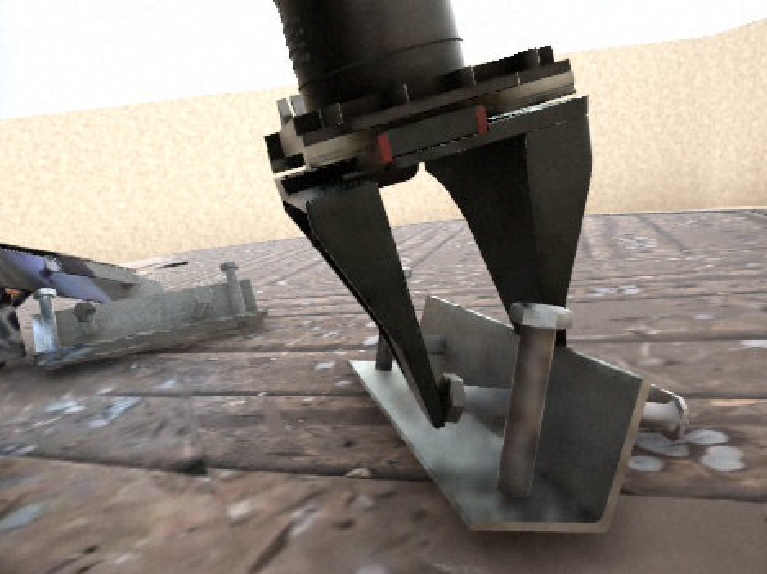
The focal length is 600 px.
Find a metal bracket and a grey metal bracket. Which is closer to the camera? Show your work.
Metal bracket: pixel (551, 406), depth ≈ 17.5 cm
Grey metal bracket: pixel (76, 334), depth ≈ 43.9 cm
Compare the depths: 17.5 < 43.9
Answer: metal bracket
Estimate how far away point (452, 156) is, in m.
0.229
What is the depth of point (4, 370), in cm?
44.2
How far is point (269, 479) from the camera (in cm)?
21.5
